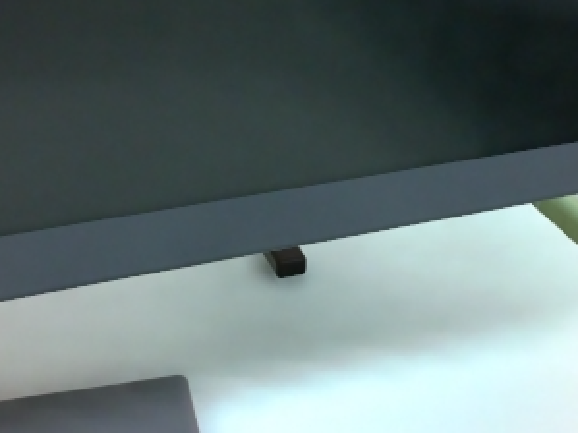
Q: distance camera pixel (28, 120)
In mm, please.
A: 136
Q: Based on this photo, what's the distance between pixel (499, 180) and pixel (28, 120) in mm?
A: 105
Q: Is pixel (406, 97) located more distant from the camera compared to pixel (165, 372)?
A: No
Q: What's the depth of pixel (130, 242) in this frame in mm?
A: 155
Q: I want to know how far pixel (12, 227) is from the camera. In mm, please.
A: 145
